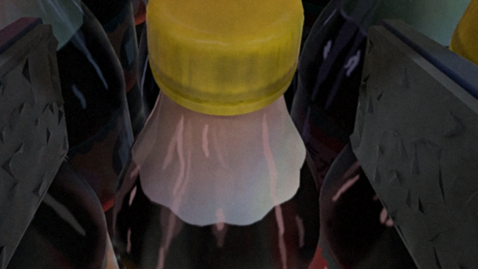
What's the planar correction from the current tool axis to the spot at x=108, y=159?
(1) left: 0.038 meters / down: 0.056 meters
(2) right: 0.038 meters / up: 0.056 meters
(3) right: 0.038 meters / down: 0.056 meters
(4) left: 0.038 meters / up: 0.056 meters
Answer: 1
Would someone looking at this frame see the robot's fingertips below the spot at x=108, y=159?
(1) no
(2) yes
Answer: 1
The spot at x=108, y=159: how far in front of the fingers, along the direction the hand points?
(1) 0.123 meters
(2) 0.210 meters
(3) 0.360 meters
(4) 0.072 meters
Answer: 4
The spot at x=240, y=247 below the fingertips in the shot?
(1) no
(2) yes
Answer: 2
